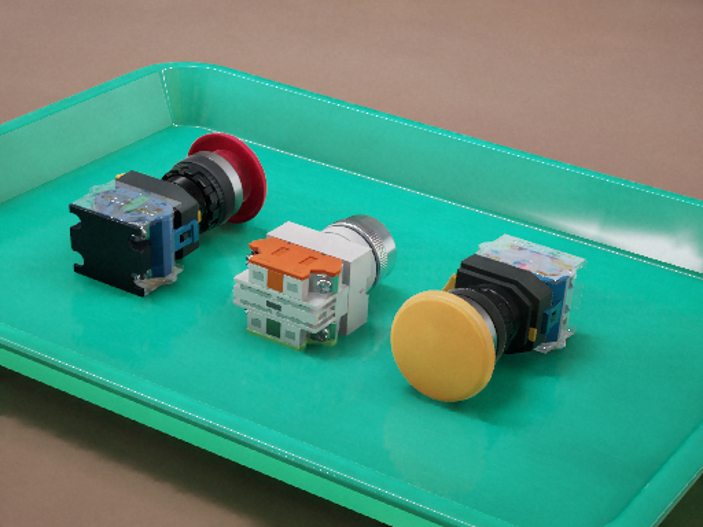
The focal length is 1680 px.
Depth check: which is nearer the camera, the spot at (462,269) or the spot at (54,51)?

The spot at (462,269)

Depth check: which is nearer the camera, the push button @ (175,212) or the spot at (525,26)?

The push button @ (175,212)

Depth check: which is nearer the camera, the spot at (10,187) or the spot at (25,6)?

The spot at (10,187)

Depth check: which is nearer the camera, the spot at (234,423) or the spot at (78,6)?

The spot at (234,423)

